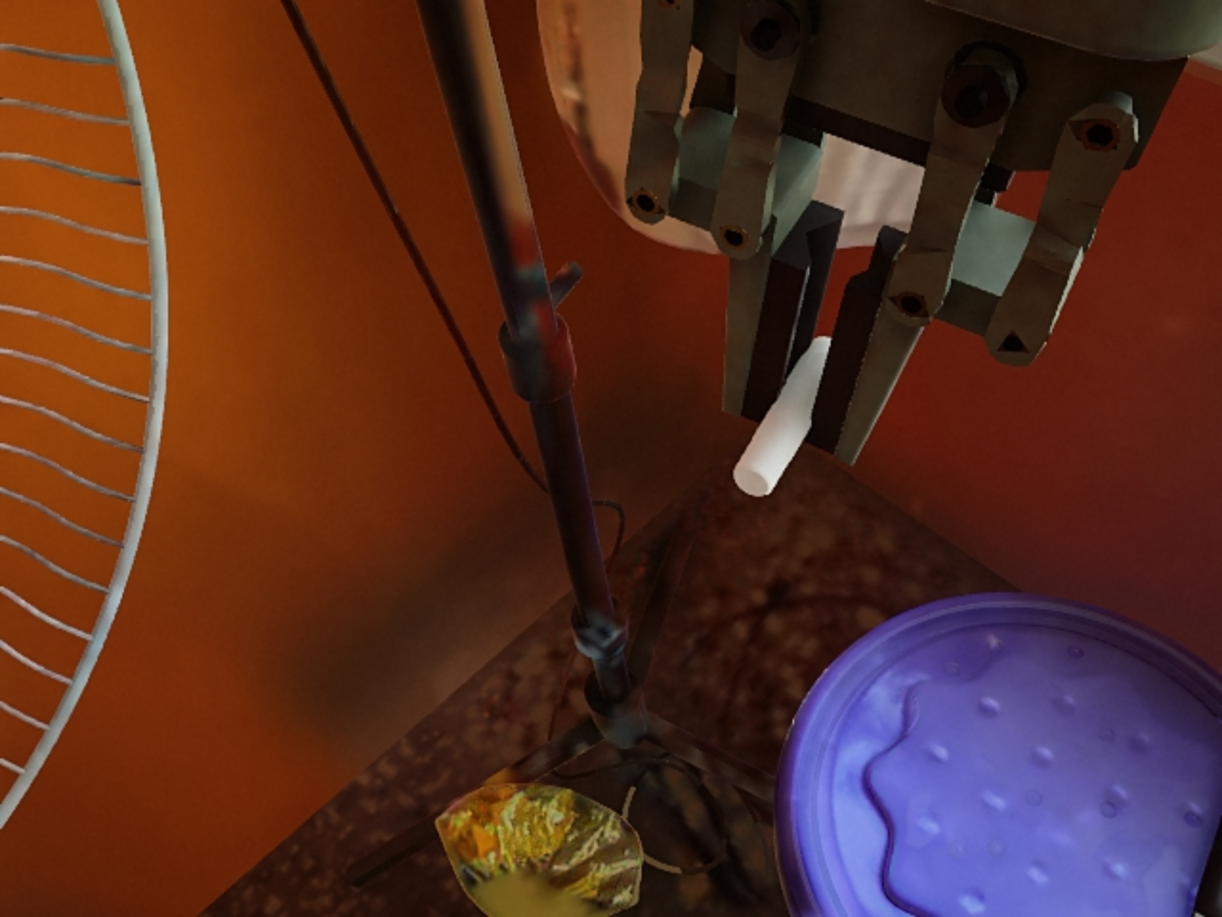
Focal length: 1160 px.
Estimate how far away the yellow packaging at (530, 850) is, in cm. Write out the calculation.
Real size ≈ 10.8 cm
Opposite edges: (444, 850), (641, 850)
Size in pixels = 641 - 444 = 197 px
Distance = focal length * real size / size in pixels = 1160 * 10.8 / 197 = 63.6 cm
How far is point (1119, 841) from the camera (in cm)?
49.8
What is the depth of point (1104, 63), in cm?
17.3
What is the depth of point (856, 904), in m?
0.492
